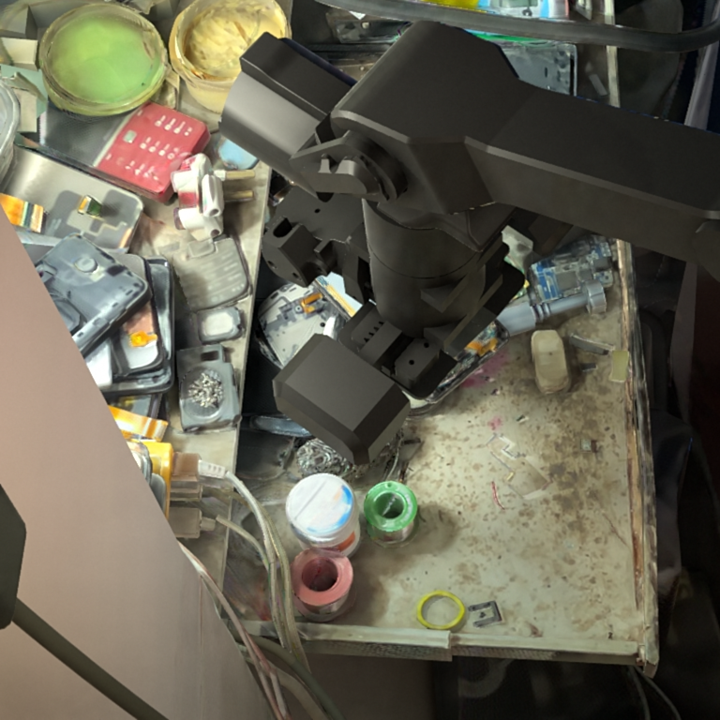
Q1. what is distance between the green dish located at x=118, y=73 and the red keypad phone located at x=148, y=157
(in centimeters) A rough figure will do. Reply in plain English.
A1. They're about 6 cm apart.

Q2. From where this photo was taken, how far away is the green dish located at x=118, y=73 (centimeters)? A rough figure will do. Reply in plain English.
A2. It's about 113 cm away.

Q3. What's the depth to the white plug adapter located at x=206, y=207 (centimeters)? A rough figure will do. Reply in plain English.
A3. Around 107 cm.

Q4. Find the distance between the point at x=592, y=130 and the point at x=361, y=372. (in centimeters) A rough figure will do. Reply in plain English.
A4. Looks like 24 cm.

Q5. What distance is the dark grey hose located at x=592, y=34 from the camera at (centimeters)? A rough figure will do. Reply in plain English.
A5. Depth: 116 cm.

Q6. What's the spatial distance between the beige small stone located at x=544, y=359 and the white plug adapter located at x=206, y=207 (centimeters)? A rough figure will do. Reply in plain English.
A6. Estimated: 21 cm.

Q7. Depth to the beige small stone located at x=544, y=359, please. (in centimeters) A rough figure will do. Reply in plain English.
A7. Close to 108 cm.

